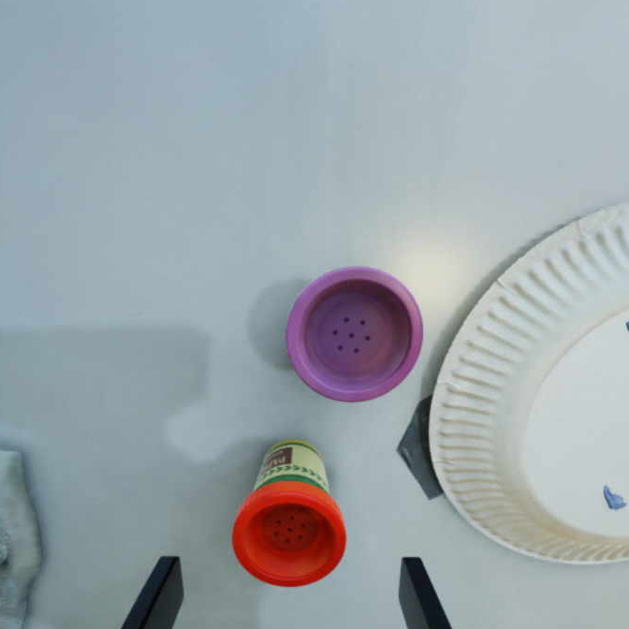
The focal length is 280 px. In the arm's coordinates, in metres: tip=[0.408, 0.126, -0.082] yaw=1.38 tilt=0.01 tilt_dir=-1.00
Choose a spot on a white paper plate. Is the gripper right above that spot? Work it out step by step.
White paper plate: at (557, 356)
Spot straight below the gripper: (292, 530)
Offset right in the picture ≈ 0.131 m
Offset up in the picture ≈ 0.077 m
Picture right, in the arm's axes = (cos(yaw), sin(yaw)) = (cos(1.38), sin(1.38)) = (0.190, 0.982)
Picture up, in the arm's axes = (-sin(yaw), cos(yaw)) = (-0.982, 0.190)
Move = offset right · picture right + offset up · picture up = 0.131 · (0.190, 0.982) + 0.077 · (-0.982, 0.190) = (-0.051, 0.143) m
Goal = tip + move = (0.408, 0.126) + (-0.051, 0.143) = (0.357, 0.269) m
Distance to move = √((-0.051)² + 0.143²) = 0.152 m
Lined up (within 0.02 m)? 0.152 ≥ 0.02, so no
